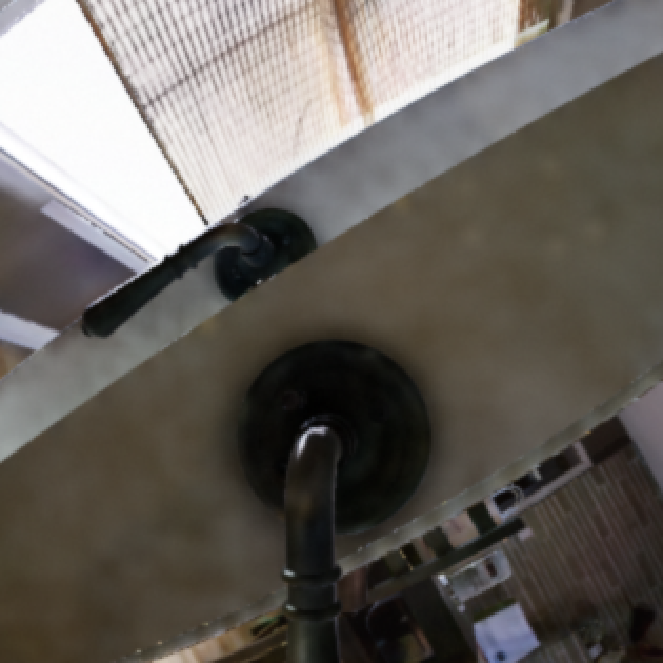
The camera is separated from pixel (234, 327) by 20.0 cm.
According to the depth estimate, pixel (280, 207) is 35.2 cm from the camera.
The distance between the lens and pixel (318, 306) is 19.7 cm.
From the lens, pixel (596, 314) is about 18.4 cm away.
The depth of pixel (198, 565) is 19.4 cm.
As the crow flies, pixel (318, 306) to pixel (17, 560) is 17.5 cm.
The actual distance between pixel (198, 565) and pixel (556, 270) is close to 17.2 cm.
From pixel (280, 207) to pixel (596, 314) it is 22.4 cm.
